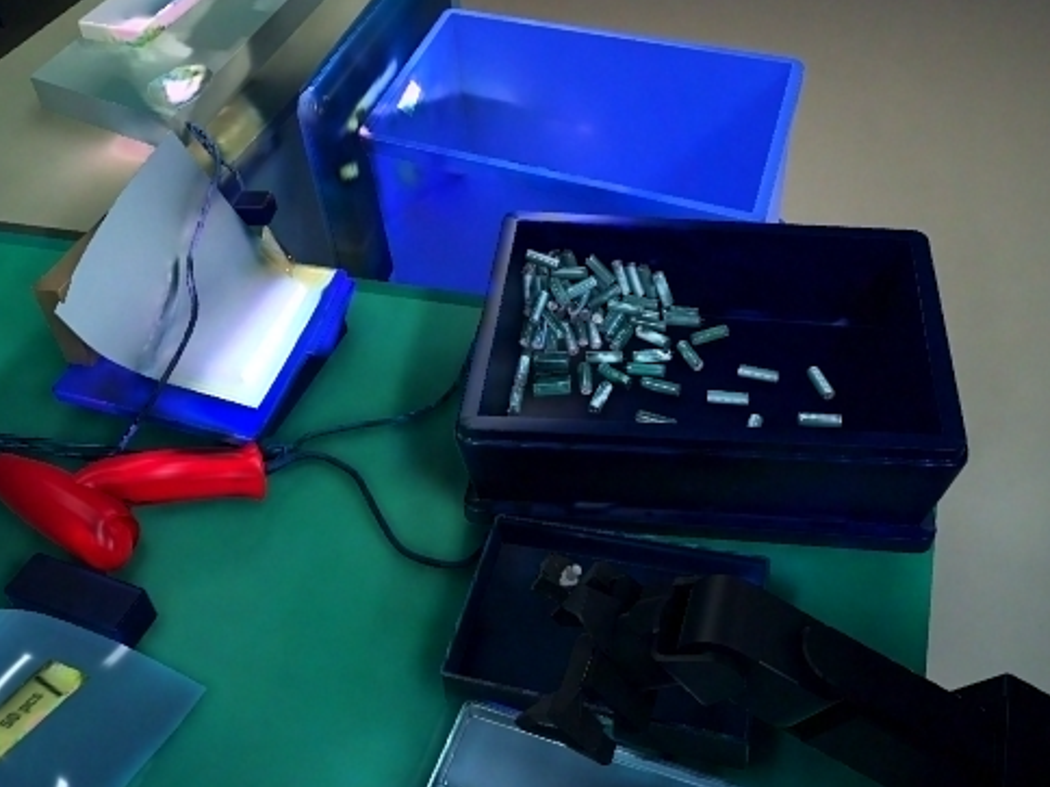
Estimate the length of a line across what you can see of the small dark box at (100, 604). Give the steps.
Real size: about 14.9 cm
Edges: (15, 576), (151, 622)
Size in pixels = sqrt((151 - 15)^2 + (622 - 576)^2) = 144 px
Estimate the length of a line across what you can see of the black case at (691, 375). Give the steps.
Real size: about 43.9 cm
Edges: (471, 361), (958, 394)
Size in pixels = sqrt((958 - 471)^2 + (394 - 361)^2) = 488 px
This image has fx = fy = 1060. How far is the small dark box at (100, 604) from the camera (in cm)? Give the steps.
Depth = focal length * real size / size in pixels = 1060 * 14.9 / 144 = 109.7 cm
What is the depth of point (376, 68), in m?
1.63
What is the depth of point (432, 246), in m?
1.60
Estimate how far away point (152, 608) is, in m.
1.03
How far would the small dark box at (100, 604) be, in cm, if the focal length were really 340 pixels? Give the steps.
Depth = focal length * real size / size in pixels = 340 * 14.9 / 144 = 35.2 cm
